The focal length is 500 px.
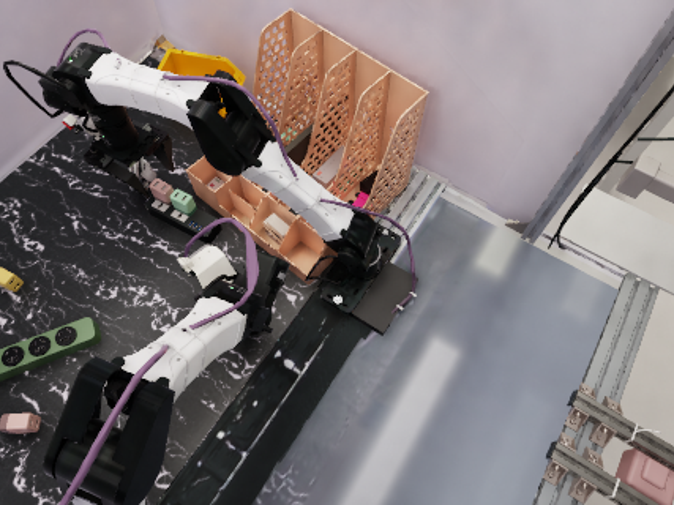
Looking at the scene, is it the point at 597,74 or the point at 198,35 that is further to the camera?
the point at 198,35

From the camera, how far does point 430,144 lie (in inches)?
41.36

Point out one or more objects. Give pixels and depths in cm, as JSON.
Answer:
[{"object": "green power strip", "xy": [11, 365], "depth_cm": 88.3}, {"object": "yellow block", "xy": [7, 278], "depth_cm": 94.9}, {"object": "pink block", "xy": [8, 422], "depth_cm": 82.9}, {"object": "black power strip", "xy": [177, 220], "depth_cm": 102.6}, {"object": "orange compartment organizer", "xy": [395, 114], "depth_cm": 97.0}]

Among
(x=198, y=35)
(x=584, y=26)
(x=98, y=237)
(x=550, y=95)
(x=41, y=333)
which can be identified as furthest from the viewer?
(x=198, y=35)

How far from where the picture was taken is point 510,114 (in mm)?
863

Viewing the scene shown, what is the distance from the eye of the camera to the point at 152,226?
1054mm

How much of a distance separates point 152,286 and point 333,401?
41.8 cm

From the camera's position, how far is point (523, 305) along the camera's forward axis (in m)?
0.982

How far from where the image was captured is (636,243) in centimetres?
105.2

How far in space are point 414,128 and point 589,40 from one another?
0.321 metres

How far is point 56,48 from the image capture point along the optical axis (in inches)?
42.83

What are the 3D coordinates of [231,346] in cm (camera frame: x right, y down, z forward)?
(-13.6, 12.1, 64.9)

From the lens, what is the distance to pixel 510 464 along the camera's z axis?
845 millimetres

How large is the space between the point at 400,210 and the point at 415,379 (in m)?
0.367

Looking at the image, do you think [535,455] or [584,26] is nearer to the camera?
[584,26]

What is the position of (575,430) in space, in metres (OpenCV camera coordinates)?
(0.425, 0.316, 0.881)

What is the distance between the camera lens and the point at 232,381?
35.64 inches

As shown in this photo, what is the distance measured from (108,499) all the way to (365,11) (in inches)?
32.43
